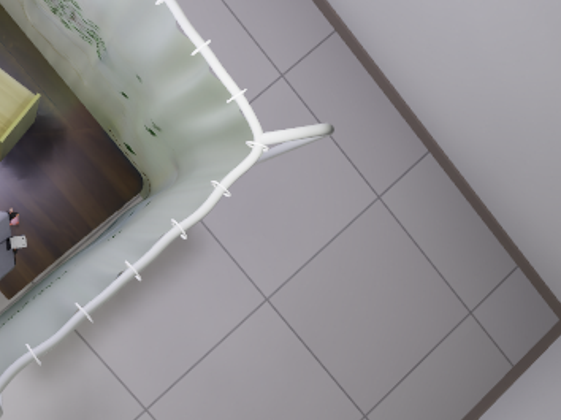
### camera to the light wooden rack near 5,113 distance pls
2.29 m

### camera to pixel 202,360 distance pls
3.48 m

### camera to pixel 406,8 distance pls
3.22 m

